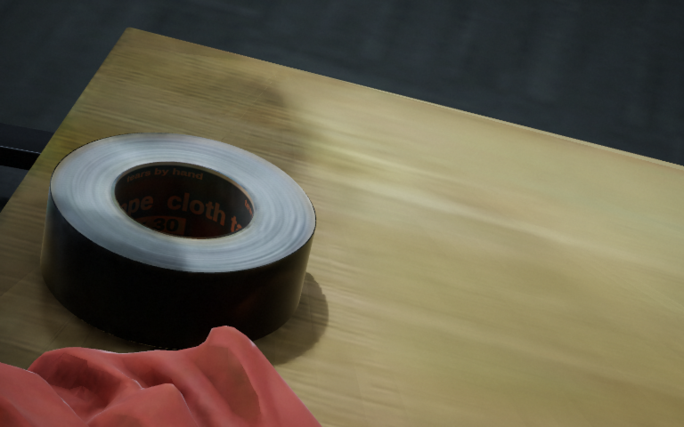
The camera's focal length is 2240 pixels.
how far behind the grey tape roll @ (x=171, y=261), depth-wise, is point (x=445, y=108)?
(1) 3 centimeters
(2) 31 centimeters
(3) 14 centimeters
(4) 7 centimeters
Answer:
2
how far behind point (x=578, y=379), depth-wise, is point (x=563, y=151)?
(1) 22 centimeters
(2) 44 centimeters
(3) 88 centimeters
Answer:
1
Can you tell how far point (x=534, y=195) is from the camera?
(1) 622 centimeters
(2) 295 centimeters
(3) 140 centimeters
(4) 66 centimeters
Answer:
3
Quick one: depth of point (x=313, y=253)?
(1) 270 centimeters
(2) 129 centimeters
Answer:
2
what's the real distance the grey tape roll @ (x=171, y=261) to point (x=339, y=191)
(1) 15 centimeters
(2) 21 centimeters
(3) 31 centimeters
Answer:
2
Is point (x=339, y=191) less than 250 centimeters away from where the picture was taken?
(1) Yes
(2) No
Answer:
1
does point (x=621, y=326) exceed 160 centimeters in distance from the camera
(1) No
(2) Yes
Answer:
1
